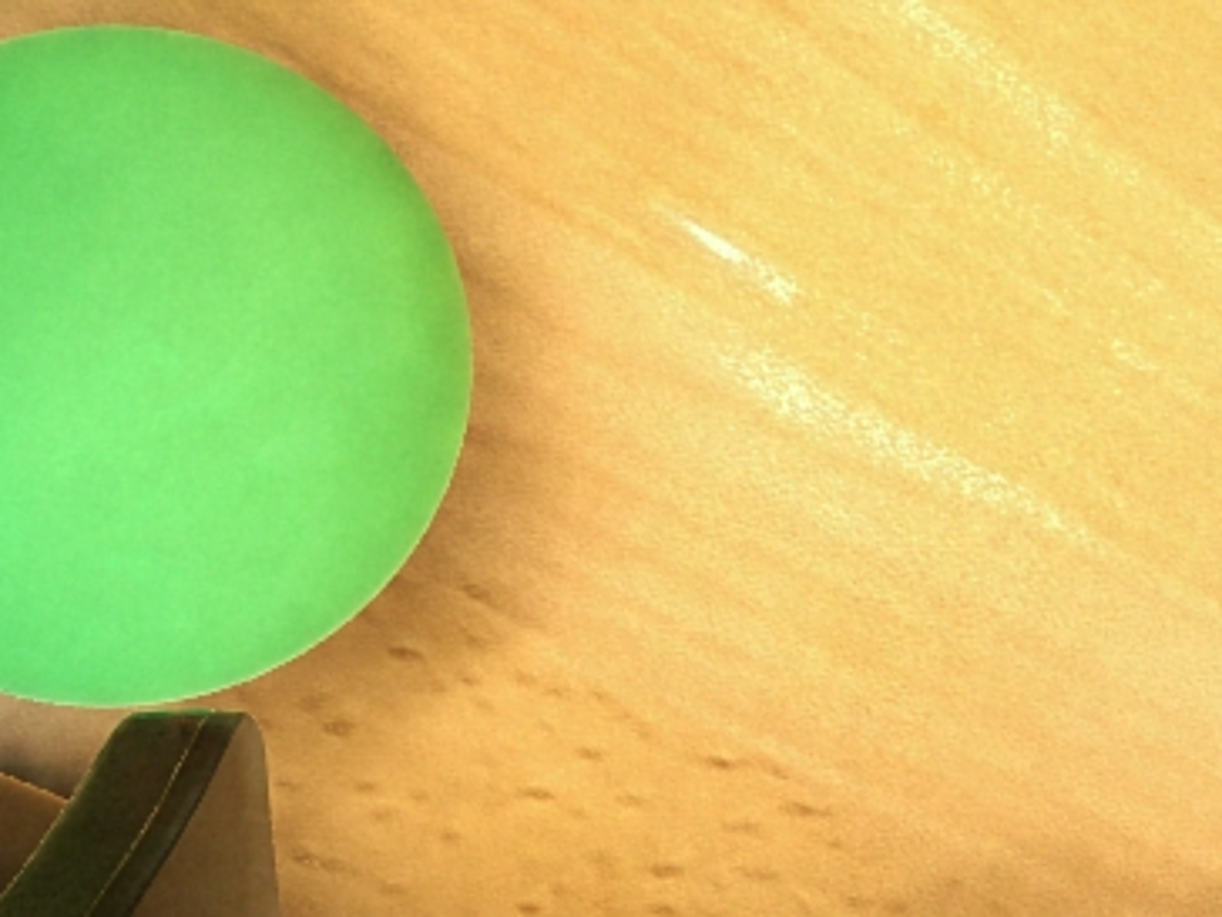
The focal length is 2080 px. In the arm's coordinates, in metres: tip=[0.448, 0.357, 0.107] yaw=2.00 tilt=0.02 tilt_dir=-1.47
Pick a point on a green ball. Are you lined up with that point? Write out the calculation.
Green ball: at (38, 230)
Where the gripper would land: (936, 320)
Error right in the picture ≈ -0.069 m
Error up in the picture ≈ 0.024 m
Picture right, in the arm's axes = (cos(yaw), sin(yaw)) = (cos(2.00), sin(2.00)) = (-0.416, 0.909)
Picture up, in the arm's axes = (-sin(yaw), cos(yaw)) = (-0.909, -0.416)
Move = error right · picture right + error up · picture up = -0.069 · (-0.416, 0.909) + 0.024 · (-0.909, -0.416) = (0.007, -0.073) m
Target = tip + move = (0.448, 0.357) + (0.007, -0.073) = (0.455, 0.284) m
Distance to move = √(0.007² + (-0.073)²) = 0.073 m
Lined up (within 0.02 m)? 0.073 ≥ 0.02, so no
